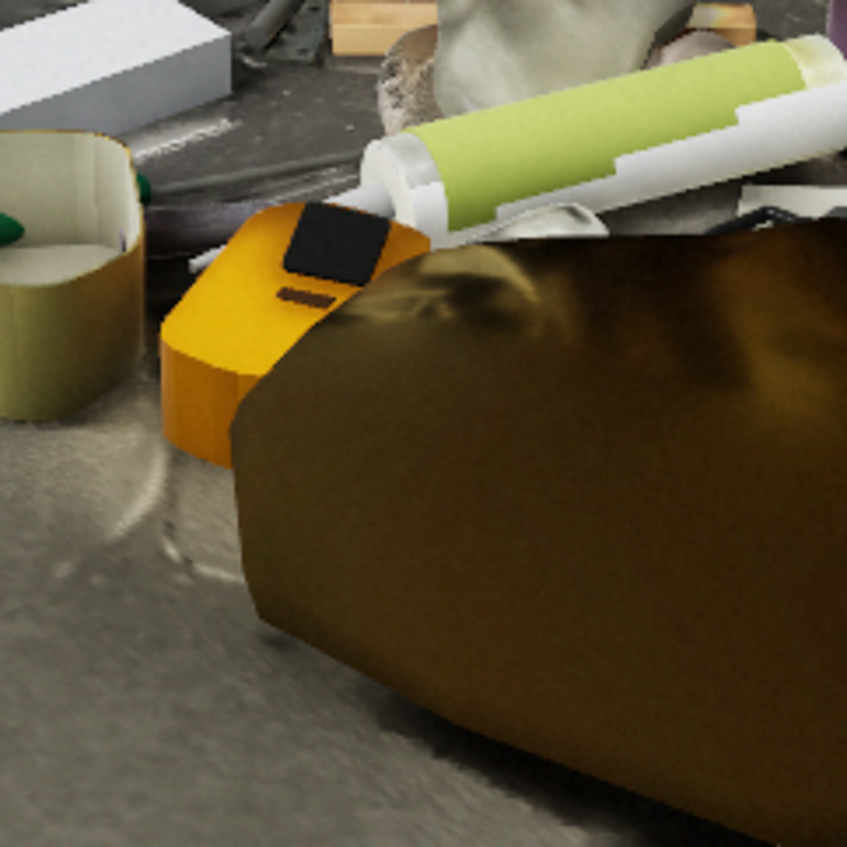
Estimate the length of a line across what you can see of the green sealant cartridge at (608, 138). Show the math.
True size ≈ 5.1 cm
Edge pixels: (595, 84), (625, 205)
Size in the image = √((625 - 595)² + (205 - 84)²) = 125 px
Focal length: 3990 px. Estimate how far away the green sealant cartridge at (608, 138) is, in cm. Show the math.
Depth = focal length · true size / size in the image = 3990 · 5.1 / 125 = 162.8 cm
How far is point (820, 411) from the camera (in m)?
1.364
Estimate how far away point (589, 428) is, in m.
1.357
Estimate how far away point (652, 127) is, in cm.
161.8
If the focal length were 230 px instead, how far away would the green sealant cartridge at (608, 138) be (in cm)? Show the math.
Depth = focal length · true size / size in the image = 230 · 5.1 / 125 = 9.4 cm
